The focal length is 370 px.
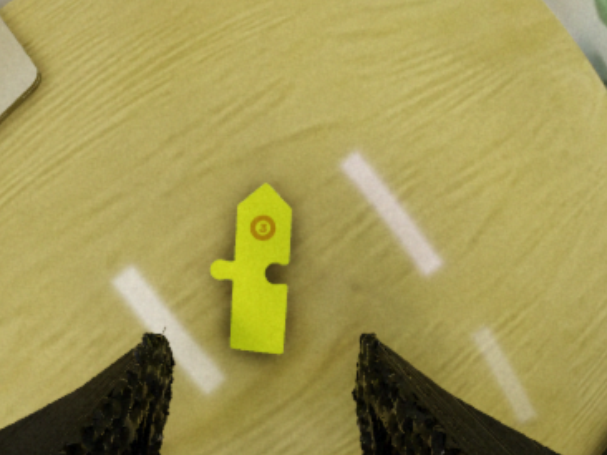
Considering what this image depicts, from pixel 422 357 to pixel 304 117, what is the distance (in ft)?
0.39

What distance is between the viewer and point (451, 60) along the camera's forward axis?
0.18 m

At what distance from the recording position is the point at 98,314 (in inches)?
5.34

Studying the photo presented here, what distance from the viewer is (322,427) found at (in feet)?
0.47

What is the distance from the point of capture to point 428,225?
0.16 m

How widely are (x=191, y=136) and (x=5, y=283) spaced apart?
4.38 inches

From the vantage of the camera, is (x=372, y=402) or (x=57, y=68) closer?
(x=372, y=402)

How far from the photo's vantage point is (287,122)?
0.16 meters

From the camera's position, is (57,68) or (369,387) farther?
(57,68)

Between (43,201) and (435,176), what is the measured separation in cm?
18.2

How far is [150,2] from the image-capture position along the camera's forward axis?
0.537ft

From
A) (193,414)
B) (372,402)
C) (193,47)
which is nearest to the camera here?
(372,402)

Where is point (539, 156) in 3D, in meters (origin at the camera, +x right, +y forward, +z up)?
(0.136, 0.182, 0.042)

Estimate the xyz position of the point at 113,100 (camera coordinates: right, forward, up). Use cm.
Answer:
(-8.7, 15.2, 6.2)

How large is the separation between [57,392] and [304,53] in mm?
197

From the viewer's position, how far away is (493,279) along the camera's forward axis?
6.49 inches

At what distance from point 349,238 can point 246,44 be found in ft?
0.35

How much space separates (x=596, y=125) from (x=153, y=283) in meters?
0.29

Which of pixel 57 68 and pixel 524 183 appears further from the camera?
pixel 524 183

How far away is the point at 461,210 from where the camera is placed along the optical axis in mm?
168

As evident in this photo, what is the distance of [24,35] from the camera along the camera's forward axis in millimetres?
151

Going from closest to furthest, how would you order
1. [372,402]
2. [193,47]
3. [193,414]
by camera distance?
[372,402] → [193,414] → [193,47]

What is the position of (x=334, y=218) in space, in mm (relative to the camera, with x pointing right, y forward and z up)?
(13, 157, 4)
